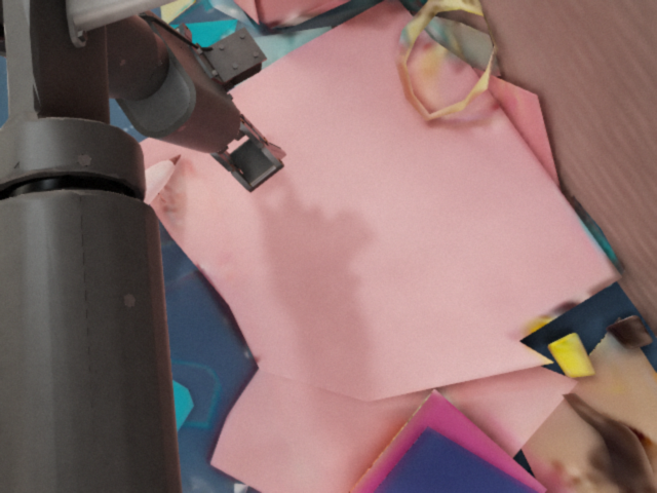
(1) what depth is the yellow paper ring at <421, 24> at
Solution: 68.4 cm.
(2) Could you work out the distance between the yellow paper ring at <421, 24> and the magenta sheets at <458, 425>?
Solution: 35.2 cm.
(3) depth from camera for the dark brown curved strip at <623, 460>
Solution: 66.8 cm.
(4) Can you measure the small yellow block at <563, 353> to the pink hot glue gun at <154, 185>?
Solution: 37.9 cm.
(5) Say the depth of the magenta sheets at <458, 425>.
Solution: 65.1 cm.
